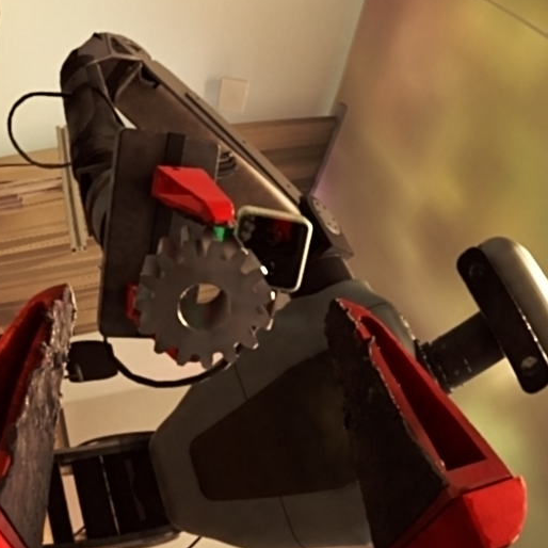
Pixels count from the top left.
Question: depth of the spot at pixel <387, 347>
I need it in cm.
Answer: 9.4 centimeters

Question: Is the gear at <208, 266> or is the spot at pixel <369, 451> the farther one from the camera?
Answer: the gear at <208, 266>

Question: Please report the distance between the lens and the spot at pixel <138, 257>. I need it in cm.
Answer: 19.9 centimeters

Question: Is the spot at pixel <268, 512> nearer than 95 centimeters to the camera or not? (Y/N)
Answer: Y

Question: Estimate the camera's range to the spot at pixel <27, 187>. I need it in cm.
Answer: 99.9 centimeters

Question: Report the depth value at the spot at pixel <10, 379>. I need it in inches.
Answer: 2.6 inches

